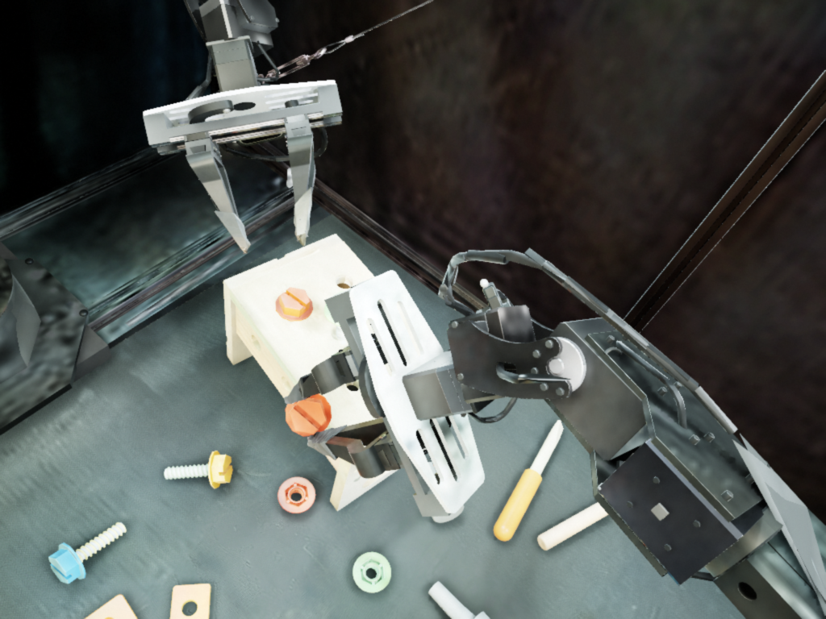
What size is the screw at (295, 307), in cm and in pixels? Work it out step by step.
True size ≈ 3.0 cm
Opposite edges: (283, 292), (305, 319)
Size in pixels = √((305 - 283)² + (319 - 292)²) = 35 px
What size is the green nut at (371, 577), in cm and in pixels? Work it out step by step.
True size ≈ 3.4 cm
Opposite edges: (371, 552), (371, 592)
Size in pixels = 592 - 552 = 40 px
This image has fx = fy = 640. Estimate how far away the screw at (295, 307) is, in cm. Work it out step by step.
Depth = focal length × true size / size in pixels = 640 × 3.0 / 35 = 54.9 cm
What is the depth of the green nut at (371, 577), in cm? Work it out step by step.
Depth = focal length × true size / size in pixels = 640 × 3.4 / 40 = 54.4 cm
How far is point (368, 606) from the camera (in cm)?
55.9
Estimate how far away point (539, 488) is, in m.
0.66
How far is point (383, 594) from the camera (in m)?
0.57
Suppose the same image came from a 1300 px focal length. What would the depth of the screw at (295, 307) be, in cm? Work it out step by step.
Depth = focal length × true size / size in pixels = 1300 × 3.0 / 35 = 111.4 cm
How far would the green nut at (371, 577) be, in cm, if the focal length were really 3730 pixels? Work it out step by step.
Depth = focal length × true size / size in pixels = 3730 × 3.4 / 40 = 317.1 cm
